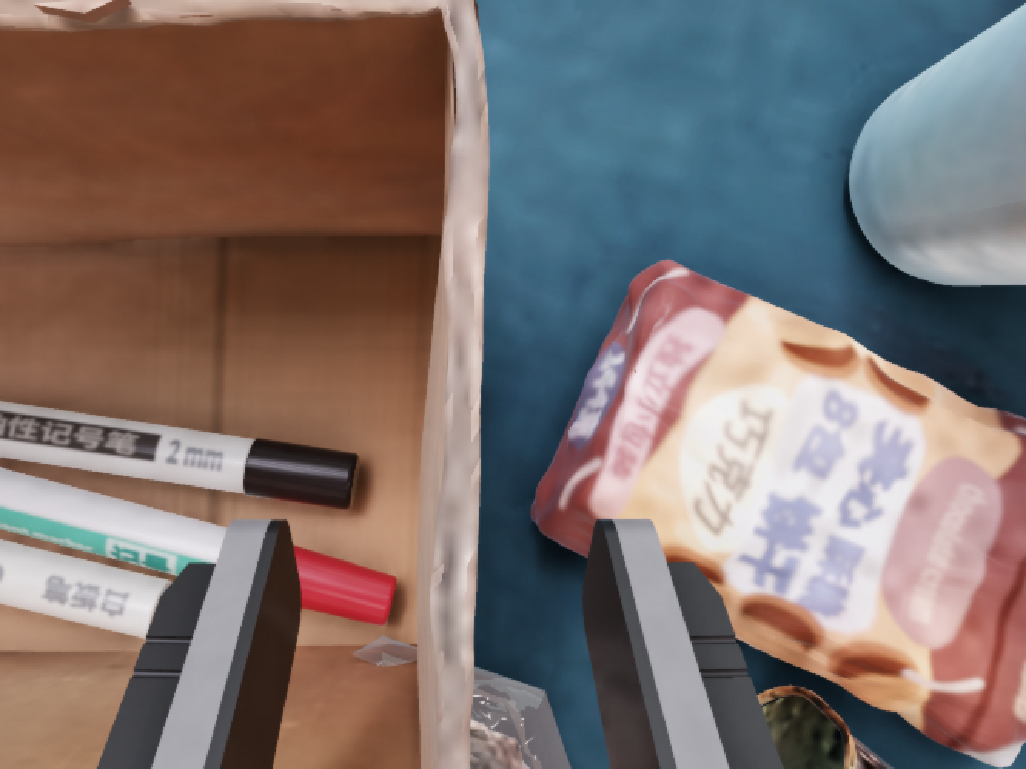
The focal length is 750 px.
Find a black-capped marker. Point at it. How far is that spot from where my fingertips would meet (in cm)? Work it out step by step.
Where the fingertips would meet: at (441, 590), depth: about 10.0 cm
Black-capped marker: at (165, 461), depth: about 21.0 cm
Ahead = object depth - fingertip depth = 21.0 - 10.0 = 11.0 cm
Right of the fingertips: about -7.8 cm
Down from the fingertips: about -0.1 cm
Total distance = sqrt(ahead^2 + right^2 + down^2) = sqrt(11.0^2 + (-7.8)^2 + (-0.1)^2) = 13.5 cm
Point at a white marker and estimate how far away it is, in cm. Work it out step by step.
Position in the image: (90, 524)
Opposite edges: (41, 539), (56, 482)
Size in the image = sqrt((56 - 41)^2 + (539 - 482)^2) = 59 px
Real size: about 1.6 cm
Distance = focal length * real size / size in the image = 750 * 1.6 / 59 = 20.3 cm
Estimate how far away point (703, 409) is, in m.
0.182
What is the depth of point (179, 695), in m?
0.077
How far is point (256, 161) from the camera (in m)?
0.134
